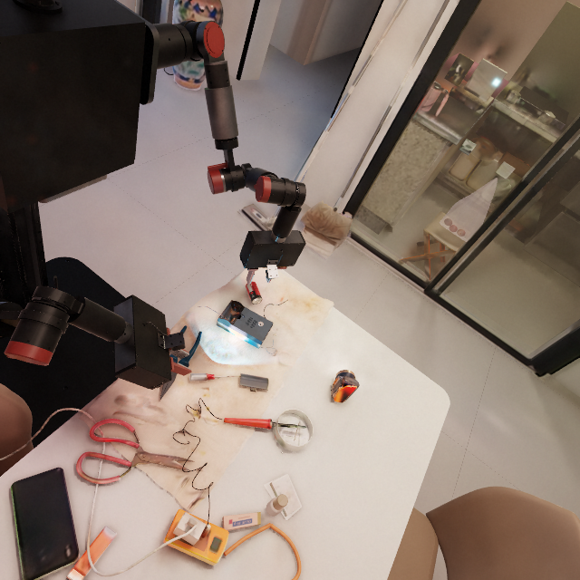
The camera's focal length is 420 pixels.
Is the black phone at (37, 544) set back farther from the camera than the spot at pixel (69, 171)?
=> nope
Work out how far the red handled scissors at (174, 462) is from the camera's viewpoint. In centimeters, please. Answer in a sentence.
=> The estimated depth of the red handled scissors at (174, 462) from the camera is 82.9 cm.
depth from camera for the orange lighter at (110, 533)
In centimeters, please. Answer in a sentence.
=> The camera sees the orange lighter at (110, 533) at a depth of 72.2 cm.
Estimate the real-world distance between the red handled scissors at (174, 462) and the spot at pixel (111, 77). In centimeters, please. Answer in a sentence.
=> The spot at pixel (111, 77) lies at a distance from the red handled scissors at (174, 462) of about 73.0 cm.
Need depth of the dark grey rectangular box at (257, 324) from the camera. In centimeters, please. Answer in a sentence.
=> From the lens, the dark grey rectangular box at (257, 324) is about 107.7 cm away.
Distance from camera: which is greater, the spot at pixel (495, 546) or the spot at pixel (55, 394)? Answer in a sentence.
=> Checking the spot at pixel (495, 546) against the spot at pixel (55, 394), the farther from the camera turns out to be the spot at pixel (55, 394).
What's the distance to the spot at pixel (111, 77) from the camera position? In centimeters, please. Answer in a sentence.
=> In camera coordinates, the spot at pixel (111, 77) has a depth of 74.8 cm.
